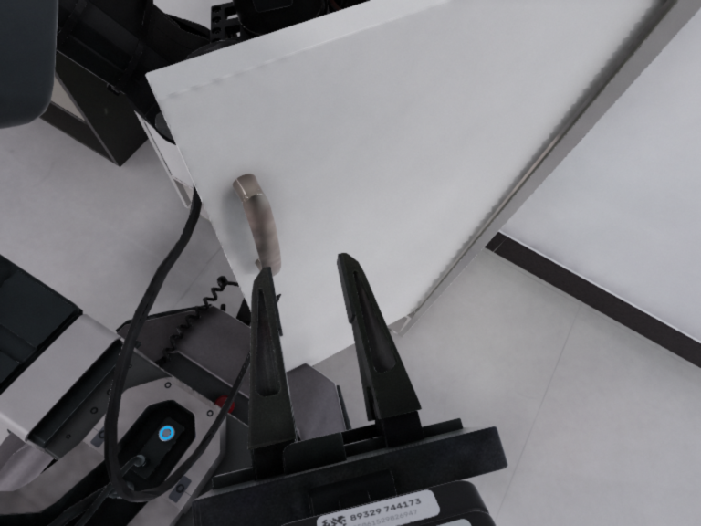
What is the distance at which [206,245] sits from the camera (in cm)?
105.7

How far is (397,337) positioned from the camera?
102.0 centimetres

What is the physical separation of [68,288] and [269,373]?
100.7 cm

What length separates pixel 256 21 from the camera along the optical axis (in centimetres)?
27.0

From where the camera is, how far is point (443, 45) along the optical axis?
0.623 feet

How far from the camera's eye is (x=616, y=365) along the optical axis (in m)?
1.043

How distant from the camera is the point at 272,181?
215 millimetres

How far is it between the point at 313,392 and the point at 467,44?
62.2 centimetres

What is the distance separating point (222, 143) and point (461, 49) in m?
0.112

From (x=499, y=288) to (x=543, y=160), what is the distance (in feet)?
2.430

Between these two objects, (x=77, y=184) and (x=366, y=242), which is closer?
(x=366, y=242)

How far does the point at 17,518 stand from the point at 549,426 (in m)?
0.940

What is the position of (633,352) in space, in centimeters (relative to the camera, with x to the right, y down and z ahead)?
(66.2, 21.0, 105.9)

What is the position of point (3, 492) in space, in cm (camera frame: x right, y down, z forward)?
(-30.3, 20.0, 39.5)

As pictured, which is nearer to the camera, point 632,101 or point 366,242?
point 366,242

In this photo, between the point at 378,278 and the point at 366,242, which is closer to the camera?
the point at 366,242

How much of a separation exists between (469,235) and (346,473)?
1.418 ft

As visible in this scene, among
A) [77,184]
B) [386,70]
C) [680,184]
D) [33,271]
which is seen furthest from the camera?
[77,184]

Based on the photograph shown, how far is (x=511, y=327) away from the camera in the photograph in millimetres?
1053

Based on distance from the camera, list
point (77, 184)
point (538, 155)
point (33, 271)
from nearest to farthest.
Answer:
point (538, 155) → point (33, 271) → point (77, 184)

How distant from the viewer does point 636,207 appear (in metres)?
0.788

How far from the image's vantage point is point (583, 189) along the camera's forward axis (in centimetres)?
81.7

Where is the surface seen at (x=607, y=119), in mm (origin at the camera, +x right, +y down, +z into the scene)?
(386, -216, 681)
